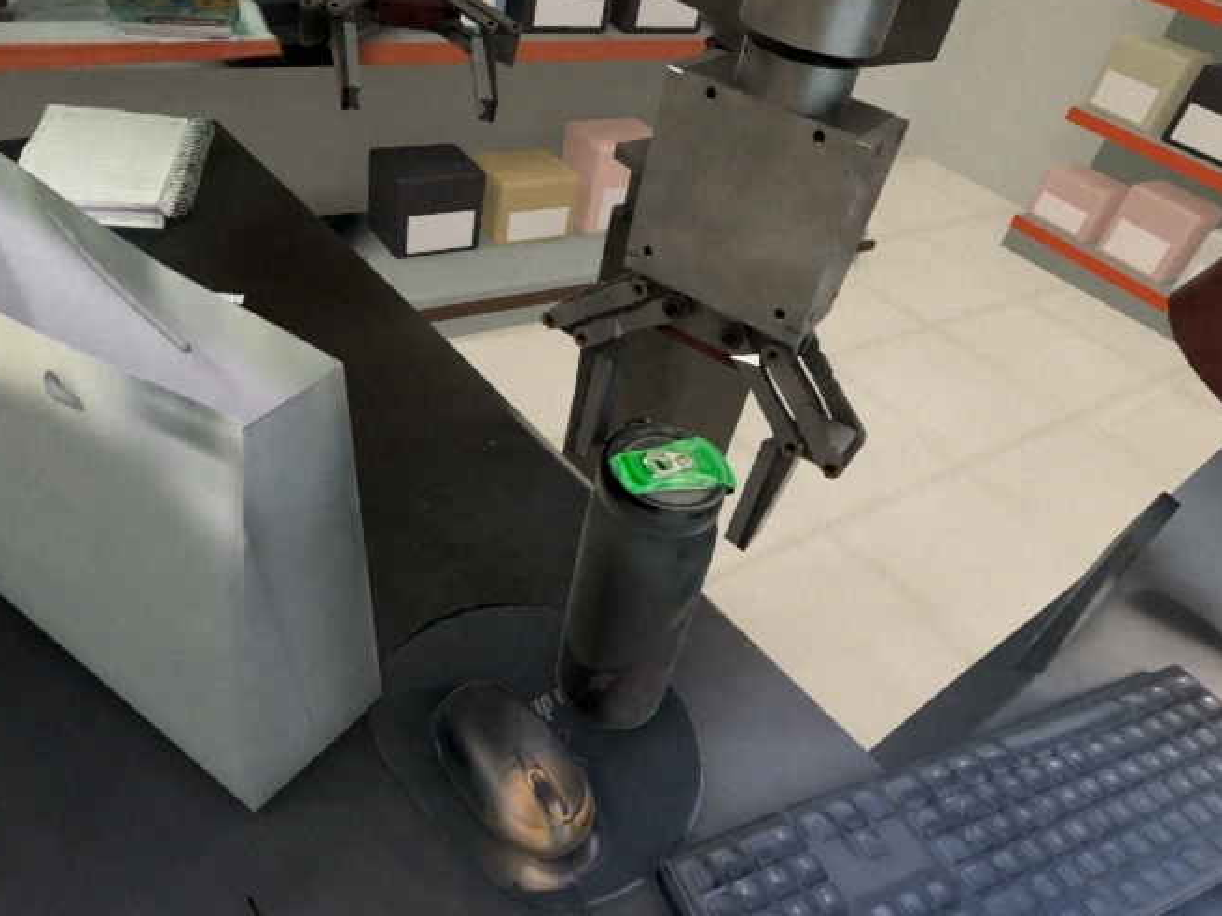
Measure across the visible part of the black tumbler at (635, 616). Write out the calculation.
Physical size ≈ 6.7 cm
Endpoints: (569, 599), (686, 630)
Size in the image = √((686 - 569)² + (630 - 599)²) = 121 px
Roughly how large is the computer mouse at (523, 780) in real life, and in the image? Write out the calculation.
Physical size ≈ 11.0 cm
Endpoints: (452, 692), (576, 846)
Size in the image = √((576 - 452)² + (846 - 692)²) = 198 px
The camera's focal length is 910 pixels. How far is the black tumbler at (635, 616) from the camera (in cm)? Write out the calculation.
Distance = focal length · physical size / size in the image = 910 · 6.7 / 121 = 50.4 cm
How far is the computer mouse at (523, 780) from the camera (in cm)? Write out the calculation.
Distance = focal length · physical size / size in the image = 910 · 11.0 / 198 = 50.6 cm
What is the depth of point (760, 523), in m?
0.42
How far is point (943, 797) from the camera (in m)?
0.53
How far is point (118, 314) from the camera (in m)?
0.47
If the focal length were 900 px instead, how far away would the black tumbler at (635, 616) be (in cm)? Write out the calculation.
Distance = focal length · physical size / size in the image = 900 · 6.7 / 121 = 49.8 cm
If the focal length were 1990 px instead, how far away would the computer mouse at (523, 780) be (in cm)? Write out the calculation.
Distance = focal length · physical size / size in the image = 1990 · 11.0 / 198 = 110.6 cm
